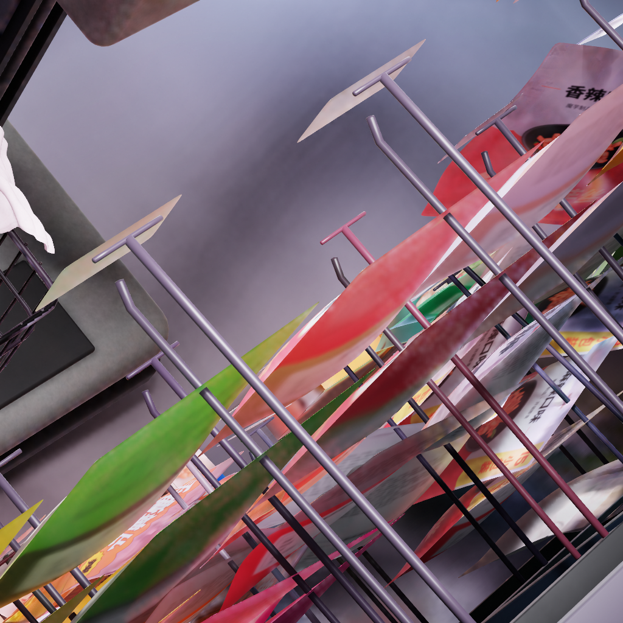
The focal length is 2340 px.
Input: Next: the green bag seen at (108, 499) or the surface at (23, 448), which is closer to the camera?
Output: The green bag seen at (108, 499).
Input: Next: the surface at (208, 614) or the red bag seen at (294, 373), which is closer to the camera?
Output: The red bag seen at (294, 373).
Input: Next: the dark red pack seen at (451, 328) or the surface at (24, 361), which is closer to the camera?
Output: The dark red pack seen at (451, 328).
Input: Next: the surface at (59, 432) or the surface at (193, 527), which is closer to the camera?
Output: The surface at (193, 527).
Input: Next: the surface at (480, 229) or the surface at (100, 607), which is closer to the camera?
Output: The surface at (100, 607).
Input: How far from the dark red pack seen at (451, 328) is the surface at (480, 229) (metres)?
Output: 0.18m.
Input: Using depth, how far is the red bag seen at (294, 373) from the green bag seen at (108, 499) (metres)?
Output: 0.18m.
